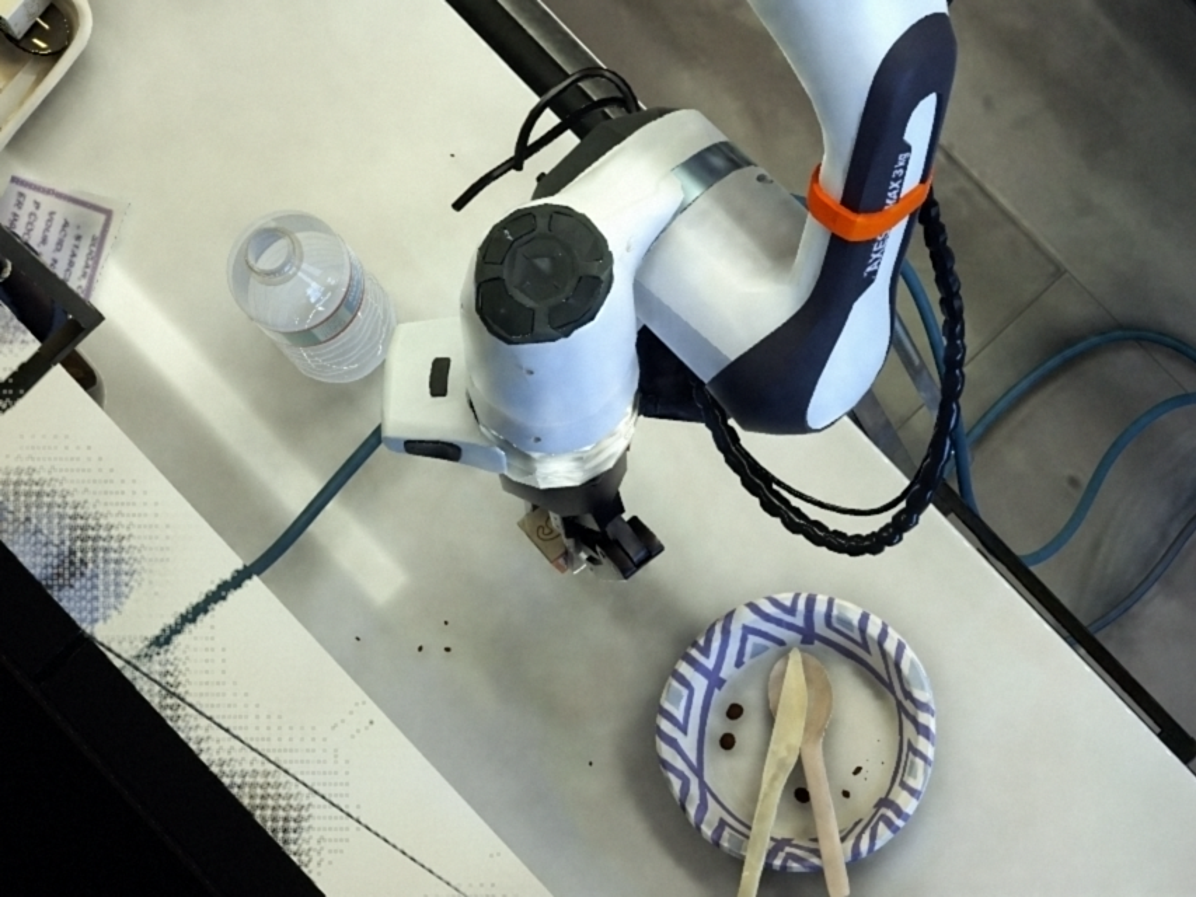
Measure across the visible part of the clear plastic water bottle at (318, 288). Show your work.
Physical size ≈ 6.5 cm
Edge pixels: (267, 337), (356, 254)
Size in pixels = √((356 − 267)² + (337 − 254)²) = 122 px
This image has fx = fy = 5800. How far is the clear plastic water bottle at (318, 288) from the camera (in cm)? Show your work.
Distance from the camera = focal length × physical size / size in pixels = 5800 × 6.5 / 122 = 309.0 cm
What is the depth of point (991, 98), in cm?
409.4
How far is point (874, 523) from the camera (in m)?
3.150
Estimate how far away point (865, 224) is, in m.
2.763
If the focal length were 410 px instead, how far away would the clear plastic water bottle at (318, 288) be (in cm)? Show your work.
Distance from the camera = focal length × physical size / size in pixels = 410 × 6.5 / 122 = 21.8 cm
